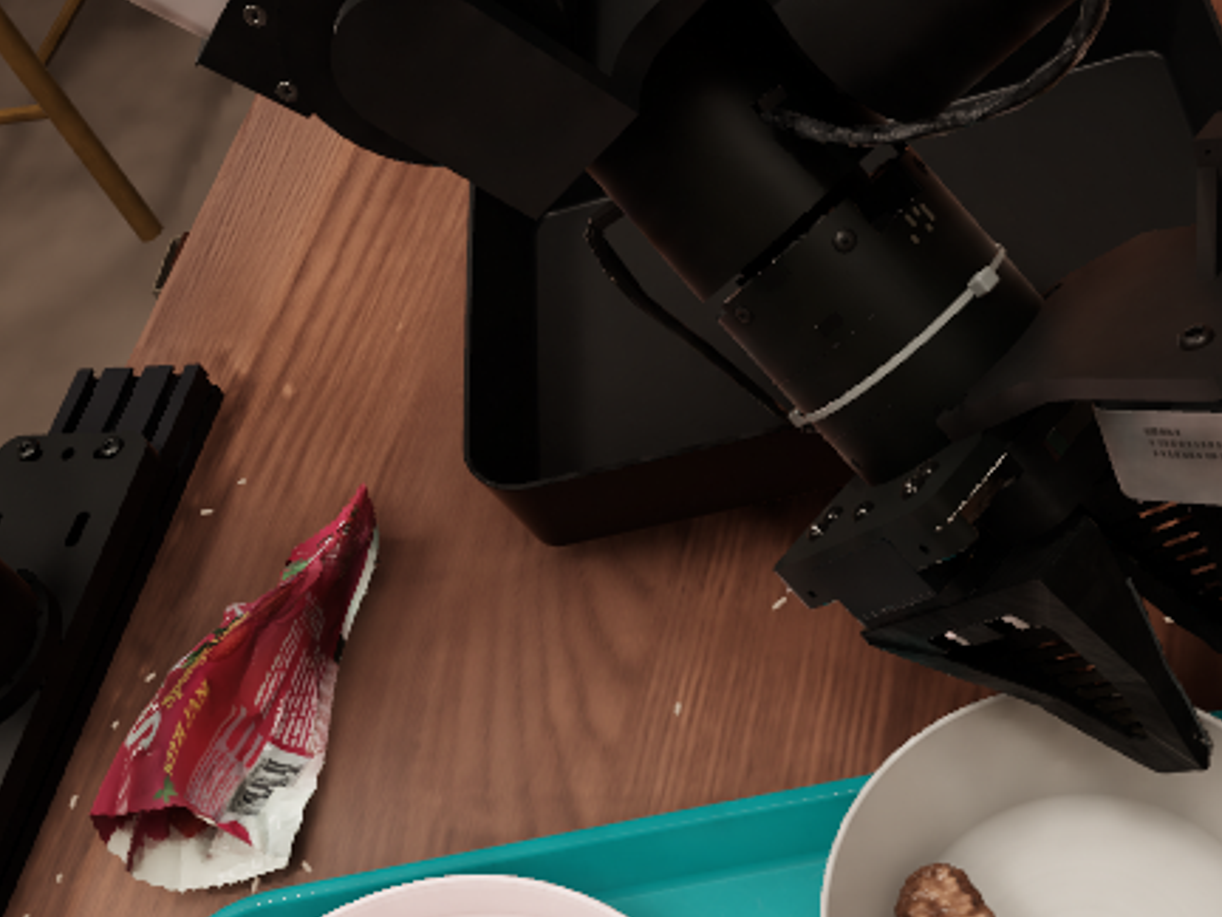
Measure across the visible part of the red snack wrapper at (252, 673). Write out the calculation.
True span ≈ 13.5 cm
Edges: (167, 888), (306, 541)
Apparent span = sqrt((306 - 167)^2 + (888 - 541)^2) = 374 px
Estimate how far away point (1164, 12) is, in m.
0.57
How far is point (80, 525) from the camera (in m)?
0.58
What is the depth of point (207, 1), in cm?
29.3
